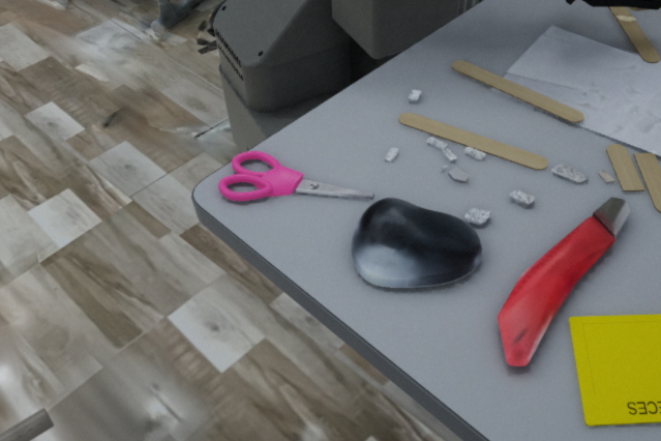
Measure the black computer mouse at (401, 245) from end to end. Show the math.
Physical size: about 10.0 cm
Edges: (353, 231), (474, 268)
Size in the image = sqrt((474 - 353)^2 + (268 - 231)^2) = 127 px
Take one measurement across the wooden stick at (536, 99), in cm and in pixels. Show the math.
Physical size: about 15.1 cm
Edges: (453, 62), (582, 120)
Size in the image = sqrt((582 - 453)^2 + (120 - 62)^2) = 141 px
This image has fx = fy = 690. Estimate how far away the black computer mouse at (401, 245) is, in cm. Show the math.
Depth = focal length * physical size / size in the image = 690 * 10.0 / 127 = 54.3 cm
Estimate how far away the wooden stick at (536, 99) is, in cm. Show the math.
Depth = focal length * physical size / size in the image = 690 * 15.1 / 141 = 73.9 cm
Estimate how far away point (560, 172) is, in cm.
61.9
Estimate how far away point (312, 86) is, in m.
1.311
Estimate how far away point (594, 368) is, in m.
0.482
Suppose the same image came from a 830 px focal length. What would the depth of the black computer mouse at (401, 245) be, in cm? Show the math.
Depth = focal length * physical size / size in the image = 830 * 10.0 / 127 = 65.4 cm
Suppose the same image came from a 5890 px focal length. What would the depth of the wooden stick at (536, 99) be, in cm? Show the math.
Depth = focal length * physical size / size in the image = 5890 * 15.1 / 141 = 630.8 cm
